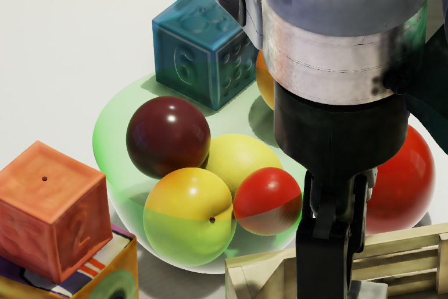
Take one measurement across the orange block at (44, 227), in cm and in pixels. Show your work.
Actual size ≈ 7.1 cm
Edges: (24, 268), (78, 161)
Size in pixels = √((78 - 24)² + (268 - 161)²) = 120 px
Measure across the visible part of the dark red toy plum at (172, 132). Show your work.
Actual size ≈ 5.4 cm
Edges: (126, 148), (207, 122)
Size in pixels = √((207 - 126)² + (148 - 122)²) = 85 px
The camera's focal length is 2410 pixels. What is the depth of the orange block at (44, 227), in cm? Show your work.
Depth = focal length · actual size / size in pixels = 2410 · 7.1 / 120 = 142.6 cm
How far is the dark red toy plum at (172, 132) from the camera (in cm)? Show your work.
Depth = focal length · actual size / size in pixels = 2410 · 5.4 / 85 = 153.1 cm
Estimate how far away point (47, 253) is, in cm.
141.4
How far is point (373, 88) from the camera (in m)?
1.277
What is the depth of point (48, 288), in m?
1.423
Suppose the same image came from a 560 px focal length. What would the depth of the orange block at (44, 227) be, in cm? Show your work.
Depth = focal length · actual size / size in pixels = 560 · 7.1 / 120 = 33.1 cm
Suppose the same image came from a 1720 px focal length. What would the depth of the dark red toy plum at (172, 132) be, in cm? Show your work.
Depth = focal length · actual size / size in pixels = 1720 · 5.4 / 85 = 109.3 cm
